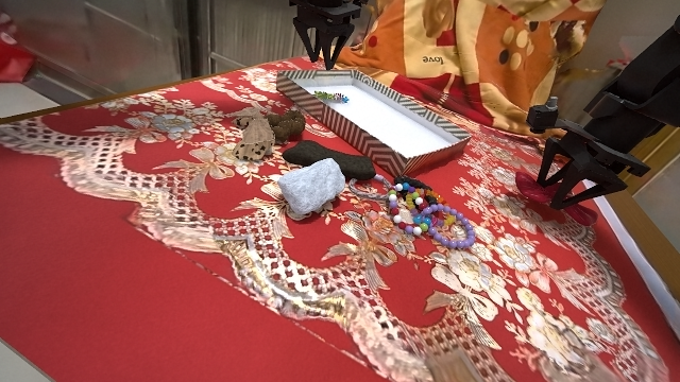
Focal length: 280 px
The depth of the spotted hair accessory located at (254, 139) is 0.364 metres.
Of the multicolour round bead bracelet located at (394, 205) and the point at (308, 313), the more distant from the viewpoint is the multicolour round bead bracelet located at (394, 205).
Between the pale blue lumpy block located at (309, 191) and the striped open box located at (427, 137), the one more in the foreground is the pale blue lumpy block.
